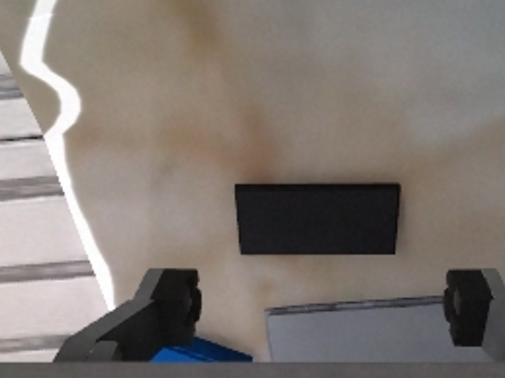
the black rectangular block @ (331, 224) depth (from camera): 20 cm
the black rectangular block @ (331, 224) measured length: 6 cm
